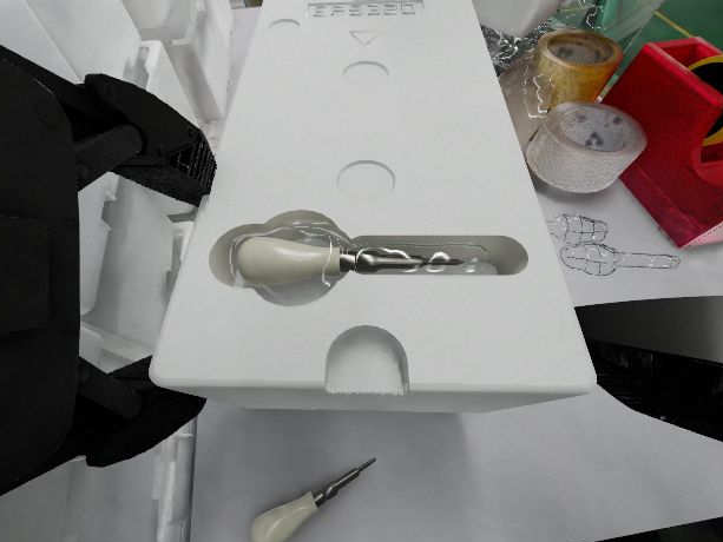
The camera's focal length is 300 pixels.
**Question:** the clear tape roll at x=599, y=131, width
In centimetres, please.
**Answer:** 9.8 cm.

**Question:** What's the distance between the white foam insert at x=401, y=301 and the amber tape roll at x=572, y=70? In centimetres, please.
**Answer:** 39.8 cm.

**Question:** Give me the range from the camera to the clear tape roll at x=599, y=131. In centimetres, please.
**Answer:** 36.1 cm.

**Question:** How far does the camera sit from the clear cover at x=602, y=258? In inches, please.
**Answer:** 12.3 in.

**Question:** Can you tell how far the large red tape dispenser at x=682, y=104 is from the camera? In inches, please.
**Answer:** 12.0 in.

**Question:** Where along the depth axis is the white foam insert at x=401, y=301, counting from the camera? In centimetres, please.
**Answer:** 12.2 cm.

